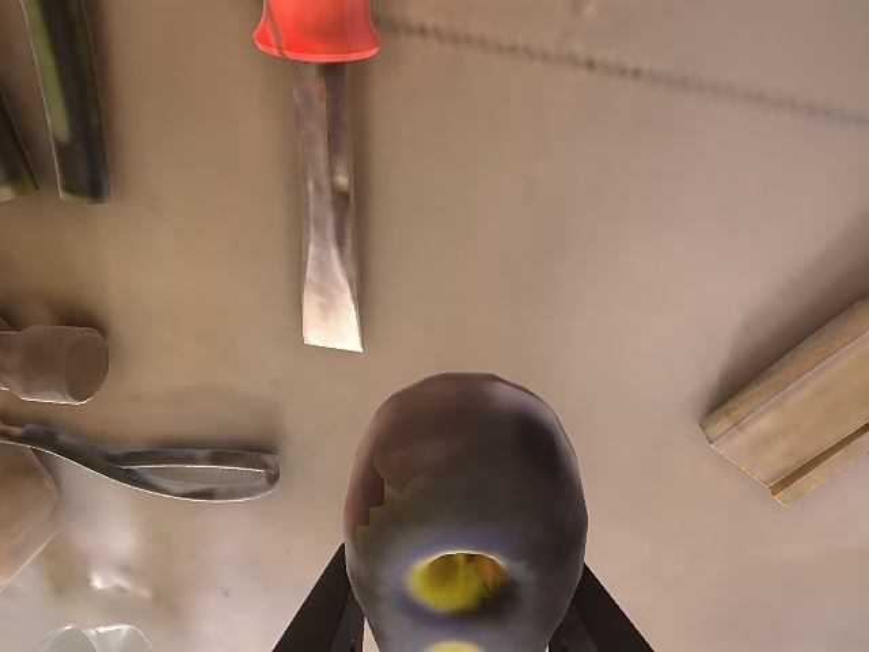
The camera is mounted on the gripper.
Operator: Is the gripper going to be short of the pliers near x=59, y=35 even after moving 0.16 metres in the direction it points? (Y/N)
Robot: N
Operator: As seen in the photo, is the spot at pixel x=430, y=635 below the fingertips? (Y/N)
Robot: Y
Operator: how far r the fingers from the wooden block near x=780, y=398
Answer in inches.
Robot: Roughly 5.9 inches
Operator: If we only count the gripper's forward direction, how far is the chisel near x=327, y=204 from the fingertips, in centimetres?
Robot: Roughly 11.0 centimetres
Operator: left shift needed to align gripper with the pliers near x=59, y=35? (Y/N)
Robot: Y
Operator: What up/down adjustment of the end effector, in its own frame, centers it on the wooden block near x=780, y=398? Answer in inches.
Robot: 1.3 inches down
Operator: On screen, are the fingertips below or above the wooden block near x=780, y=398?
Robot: Below
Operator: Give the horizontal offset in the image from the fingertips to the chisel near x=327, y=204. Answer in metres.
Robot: 0.037 metres left
